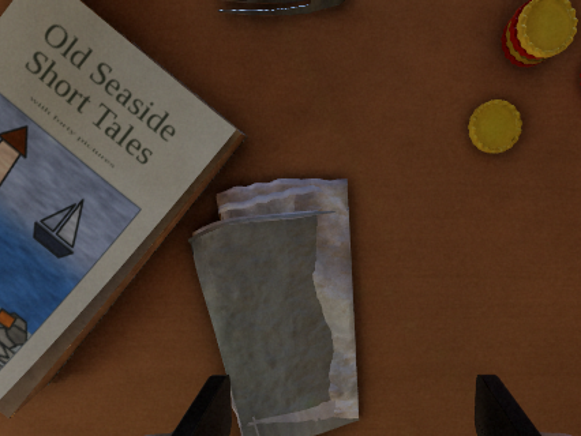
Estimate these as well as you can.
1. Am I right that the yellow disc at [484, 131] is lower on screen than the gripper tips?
no
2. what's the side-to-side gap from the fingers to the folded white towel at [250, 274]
left 0.059 m
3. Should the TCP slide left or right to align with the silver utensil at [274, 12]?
left
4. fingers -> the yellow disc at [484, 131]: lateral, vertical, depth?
right 0.084 m; up 0.105 m; forward 0.101 m
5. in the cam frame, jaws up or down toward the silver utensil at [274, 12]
up
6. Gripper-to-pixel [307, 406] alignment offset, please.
left 0.026 m; down 0.068 m
